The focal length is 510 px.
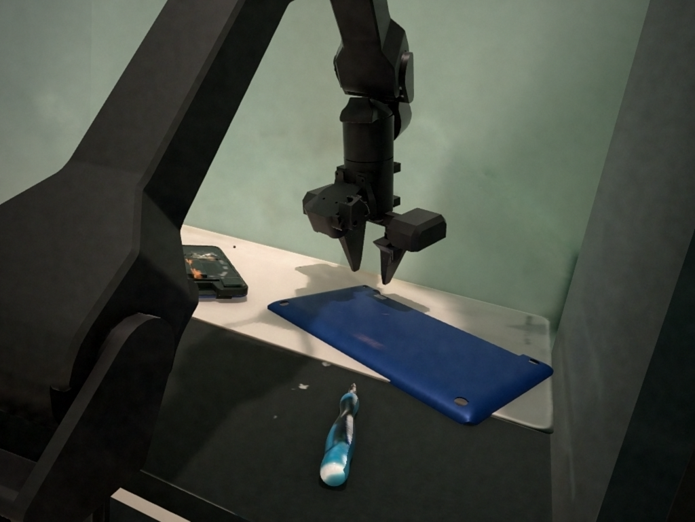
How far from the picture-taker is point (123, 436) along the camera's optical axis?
175 millimetres

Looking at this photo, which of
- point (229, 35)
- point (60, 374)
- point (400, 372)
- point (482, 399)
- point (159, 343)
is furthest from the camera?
point (400, 372)

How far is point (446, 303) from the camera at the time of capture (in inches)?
25.86

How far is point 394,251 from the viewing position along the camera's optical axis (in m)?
0.60

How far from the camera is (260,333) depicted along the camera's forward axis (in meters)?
0.48

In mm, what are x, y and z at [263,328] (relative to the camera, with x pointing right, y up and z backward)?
(-82, -66, -497)

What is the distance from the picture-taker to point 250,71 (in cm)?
24.9

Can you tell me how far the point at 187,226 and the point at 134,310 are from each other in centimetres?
69.5

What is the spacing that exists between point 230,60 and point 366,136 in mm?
320

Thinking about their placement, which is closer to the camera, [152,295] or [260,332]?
[152,295]

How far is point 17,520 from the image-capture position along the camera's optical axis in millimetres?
139

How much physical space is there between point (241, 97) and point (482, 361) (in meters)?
0.34

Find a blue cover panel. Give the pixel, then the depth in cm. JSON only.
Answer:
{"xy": [407, 351], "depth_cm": 47.2}

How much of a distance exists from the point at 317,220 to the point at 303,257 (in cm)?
22.4

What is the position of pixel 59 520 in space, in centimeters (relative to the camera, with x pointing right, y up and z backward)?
(-8.7, -7.8, -15.2)

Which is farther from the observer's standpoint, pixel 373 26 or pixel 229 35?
pixel 373 26

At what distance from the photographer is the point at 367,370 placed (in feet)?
1.46

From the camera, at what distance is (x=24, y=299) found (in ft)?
0.54
